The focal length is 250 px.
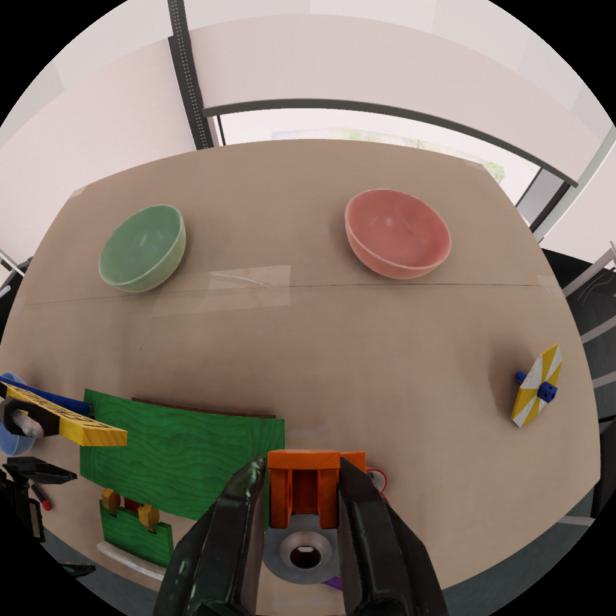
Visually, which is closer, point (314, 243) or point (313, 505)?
point (313, 505)

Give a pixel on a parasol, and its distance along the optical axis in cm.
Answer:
(524,409), 18.9 cm

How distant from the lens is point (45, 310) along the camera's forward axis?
10.41 inches

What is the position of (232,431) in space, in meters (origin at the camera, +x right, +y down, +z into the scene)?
(-0.049, 0.081, 0.142)

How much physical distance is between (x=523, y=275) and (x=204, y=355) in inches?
19.34

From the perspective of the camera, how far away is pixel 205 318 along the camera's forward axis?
0.869ft

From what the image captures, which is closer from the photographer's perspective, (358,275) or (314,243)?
(358,275)

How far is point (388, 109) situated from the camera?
0.481m

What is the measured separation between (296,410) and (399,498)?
0.142 meters

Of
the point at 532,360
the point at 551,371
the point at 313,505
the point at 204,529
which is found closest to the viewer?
the point at 204,529

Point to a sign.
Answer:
(98, 434)

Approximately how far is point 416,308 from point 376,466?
0.596ft

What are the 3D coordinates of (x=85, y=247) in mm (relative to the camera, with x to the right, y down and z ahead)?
(-427, -116, 324)

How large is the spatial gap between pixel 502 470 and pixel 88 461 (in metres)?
0.424

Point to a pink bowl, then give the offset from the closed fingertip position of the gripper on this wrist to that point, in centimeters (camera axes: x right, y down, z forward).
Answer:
(404,228), offset (13.5, -16.3, 24.1)

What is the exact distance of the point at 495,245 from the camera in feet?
1.077

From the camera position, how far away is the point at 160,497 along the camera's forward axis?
115 mm

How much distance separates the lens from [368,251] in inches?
9.33

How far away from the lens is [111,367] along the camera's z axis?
0.765ft

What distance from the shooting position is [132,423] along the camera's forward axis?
0.453 ft

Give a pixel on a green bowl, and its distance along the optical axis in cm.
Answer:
[135, 240], 29.2 cm
